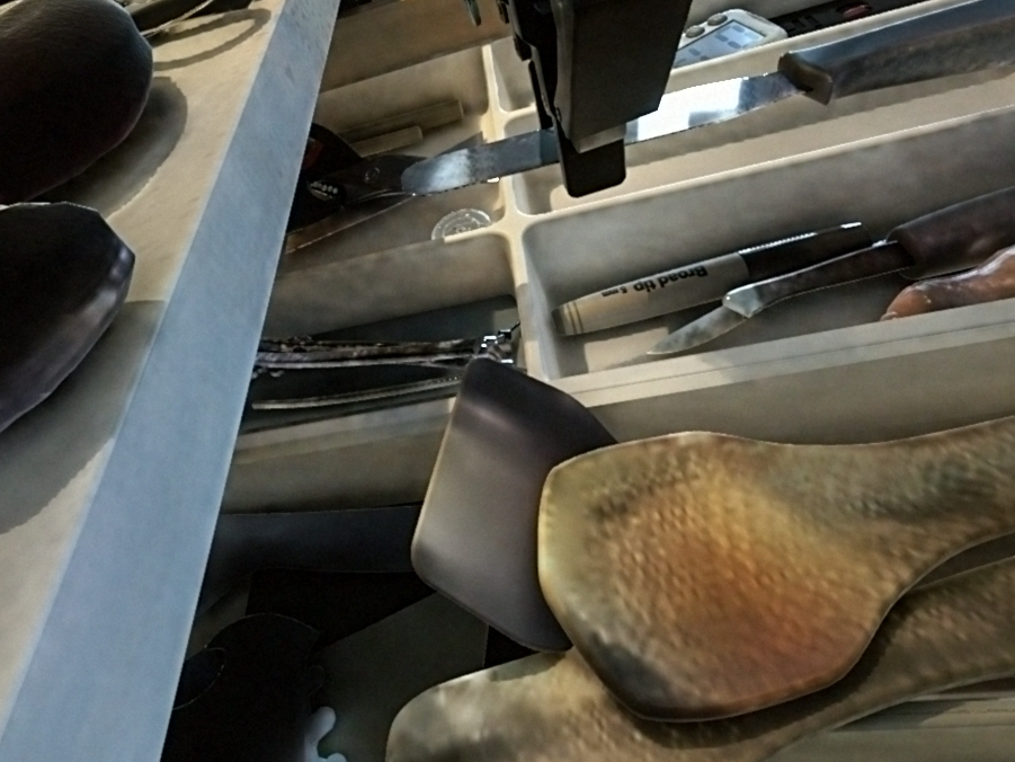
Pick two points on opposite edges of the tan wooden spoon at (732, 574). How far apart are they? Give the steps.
Physical size ≈ 9.8 cm
Endpoints: (540, 584), (938, 564)
Size in pixels = √((938 - 540)² + (584 - 564)²) = 399 px
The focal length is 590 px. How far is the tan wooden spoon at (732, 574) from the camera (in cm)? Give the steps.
Distance = focal length · physical size / size in pixels = 590 · 9.8 / 399 = 14.5 cm
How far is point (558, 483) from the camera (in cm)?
17.4
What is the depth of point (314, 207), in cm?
38.1
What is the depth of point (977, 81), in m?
0.310
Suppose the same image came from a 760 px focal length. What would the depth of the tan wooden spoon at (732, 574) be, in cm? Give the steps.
Distance = focal length · physical size / size in pixels = 760 · 9.8 / 399 = 18.7 cm
